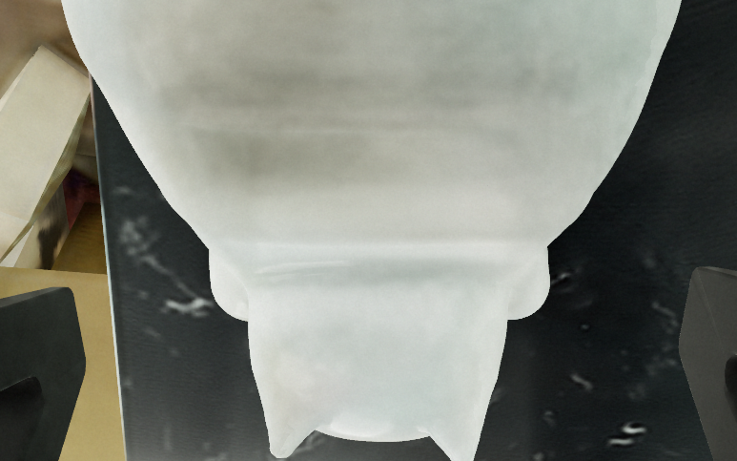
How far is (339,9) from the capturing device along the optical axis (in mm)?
86

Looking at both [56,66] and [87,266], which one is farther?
[87,266]

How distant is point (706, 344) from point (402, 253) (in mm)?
67

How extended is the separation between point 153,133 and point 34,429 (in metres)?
0.041

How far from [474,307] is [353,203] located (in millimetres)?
58

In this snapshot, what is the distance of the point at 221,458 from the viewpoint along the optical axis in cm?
29.8

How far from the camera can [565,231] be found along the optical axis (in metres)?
0.213

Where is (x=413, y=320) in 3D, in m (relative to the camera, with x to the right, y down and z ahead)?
(0.010, 0.019, 0.167)

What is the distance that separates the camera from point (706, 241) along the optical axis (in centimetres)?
21.4

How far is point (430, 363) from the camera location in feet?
0.551

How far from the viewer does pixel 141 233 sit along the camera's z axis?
21.6 centimetres

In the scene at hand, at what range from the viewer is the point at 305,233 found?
143 mm

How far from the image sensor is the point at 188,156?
0.110 meters

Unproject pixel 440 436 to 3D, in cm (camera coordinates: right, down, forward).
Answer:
(1.6, 4.7, 17.6)

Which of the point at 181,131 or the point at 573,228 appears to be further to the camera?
the point at 573,228

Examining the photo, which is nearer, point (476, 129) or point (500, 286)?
point (476, 129)

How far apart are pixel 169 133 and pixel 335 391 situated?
85 mm

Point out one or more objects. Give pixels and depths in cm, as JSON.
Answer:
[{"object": "cream bag", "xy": [6, 208], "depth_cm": 68.5}]
